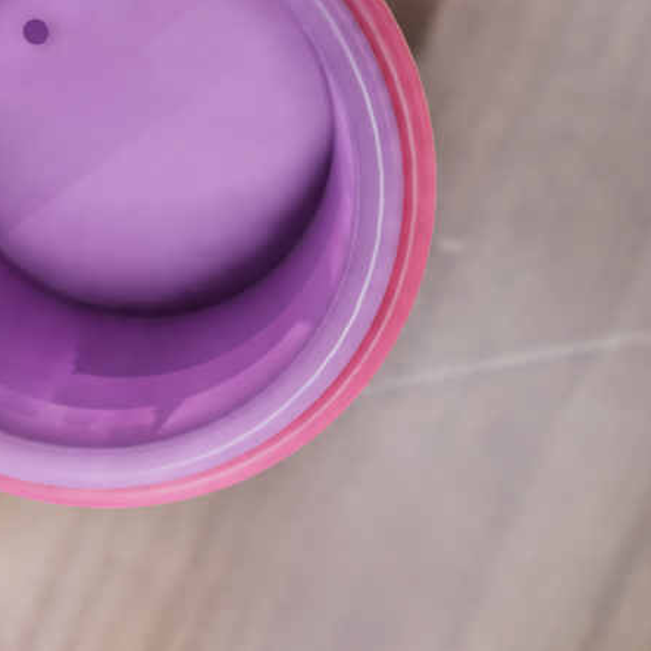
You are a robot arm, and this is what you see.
The estimated depth of the purple container at (21, 162) from the camera is 20 cm.
Measured from the camera, the closer of the spot at pixel (166, 435) and the spot at pixel (43, 237) is the spot at pixel (166, 435).
The purple container at (21, 162) lies at a distance from the spot at pixel (221, 475) of about 5 cm.
A straight line from the spot at pixel (62, 400) to the spot at pixel (43, 237) would be 3 cm long.
